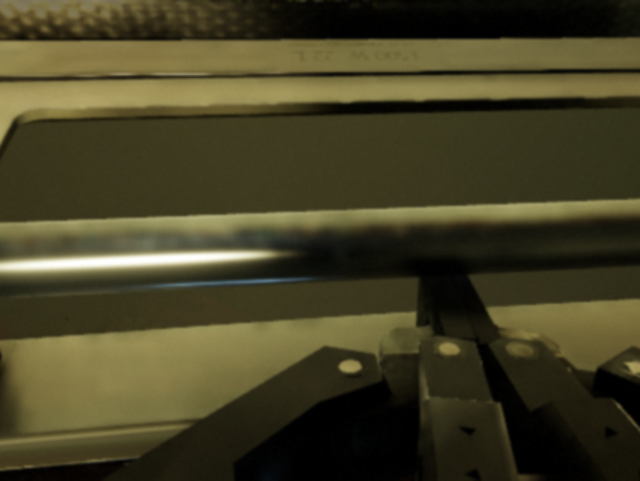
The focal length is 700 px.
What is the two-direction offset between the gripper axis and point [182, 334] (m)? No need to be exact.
0.06 metres to the left; 0.01 metres down
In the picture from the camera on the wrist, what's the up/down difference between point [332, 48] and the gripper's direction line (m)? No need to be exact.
0.04 metres up
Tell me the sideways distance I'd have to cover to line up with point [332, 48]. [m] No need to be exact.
0.02 metres to the left
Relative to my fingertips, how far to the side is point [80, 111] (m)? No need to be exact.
0.12 metres to the left
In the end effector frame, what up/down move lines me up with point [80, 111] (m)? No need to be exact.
0.02 metres up
